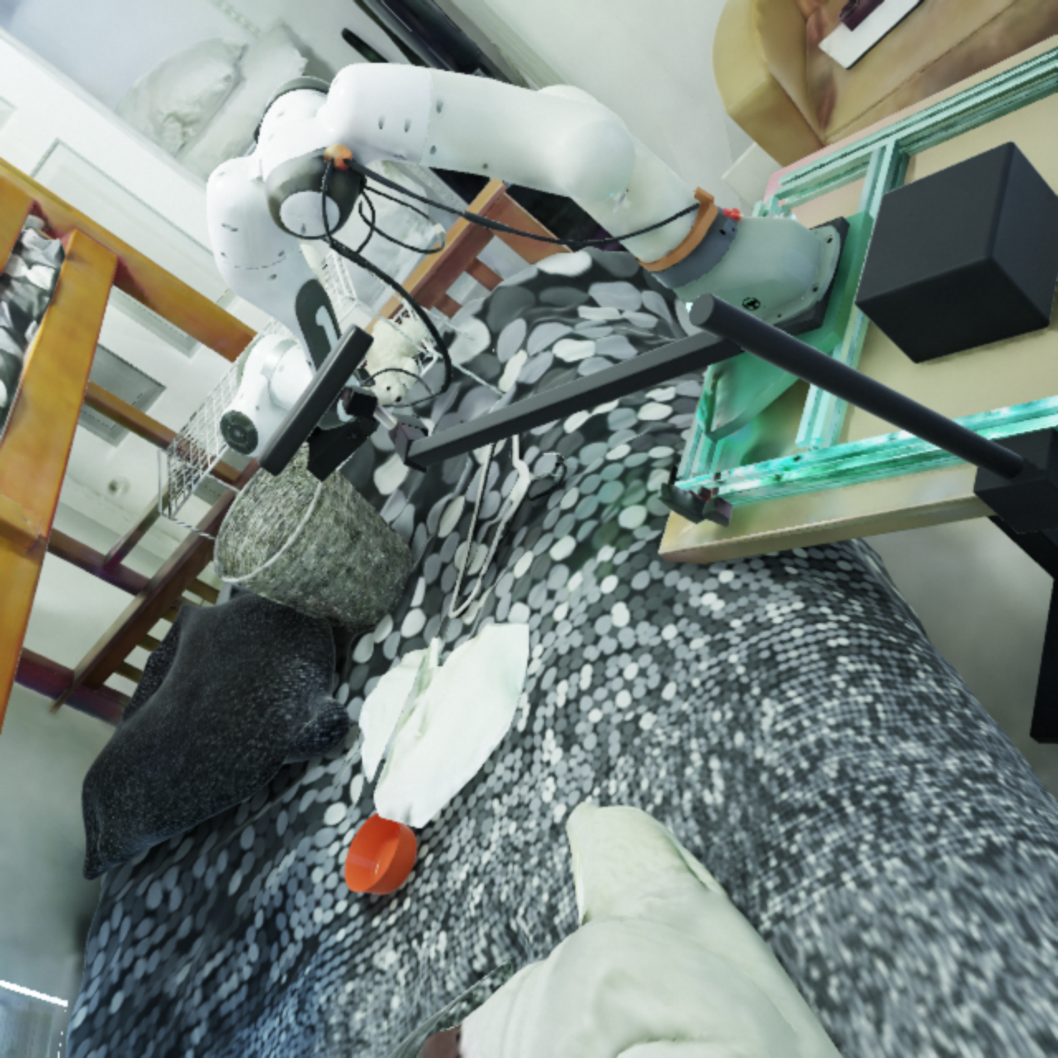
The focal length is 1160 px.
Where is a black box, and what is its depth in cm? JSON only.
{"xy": [964, 227], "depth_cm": 124.9}
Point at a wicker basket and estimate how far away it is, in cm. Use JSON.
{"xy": [359, 615], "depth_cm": 206.8}
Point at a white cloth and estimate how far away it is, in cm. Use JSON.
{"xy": [425, 733], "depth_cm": 166.8}
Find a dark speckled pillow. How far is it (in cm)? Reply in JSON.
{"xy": [210, 751], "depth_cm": 203.6}
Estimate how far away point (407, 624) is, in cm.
201.8
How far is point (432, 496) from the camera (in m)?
2.172
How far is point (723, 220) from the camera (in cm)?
148.6
